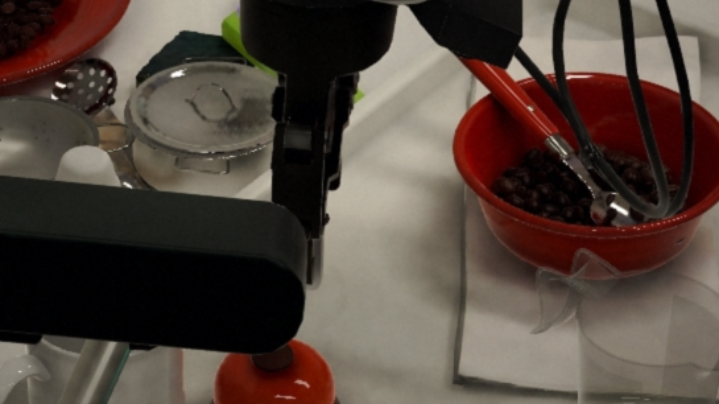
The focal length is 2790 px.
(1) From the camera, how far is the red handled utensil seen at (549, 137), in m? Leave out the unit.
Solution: 1.63
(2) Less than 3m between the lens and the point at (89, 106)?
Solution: Yep.
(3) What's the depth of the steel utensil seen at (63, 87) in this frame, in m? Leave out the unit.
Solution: 1.75
